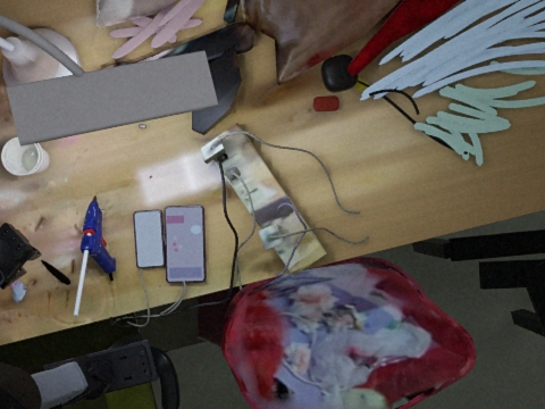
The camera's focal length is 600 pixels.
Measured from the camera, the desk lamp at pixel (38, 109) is 77.8 cm away.
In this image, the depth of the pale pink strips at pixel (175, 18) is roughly 117.0 cm.
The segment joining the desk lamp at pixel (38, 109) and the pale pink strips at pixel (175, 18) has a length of 47.4 cm.
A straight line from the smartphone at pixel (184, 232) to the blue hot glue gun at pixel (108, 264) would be 15.6 cm long.
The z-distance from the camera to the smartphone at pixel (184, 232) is 116.9 cm.
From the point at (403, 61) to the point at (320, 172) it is 27.0 cm.
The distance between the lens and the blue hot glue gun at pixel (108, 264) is 113.6 cm.
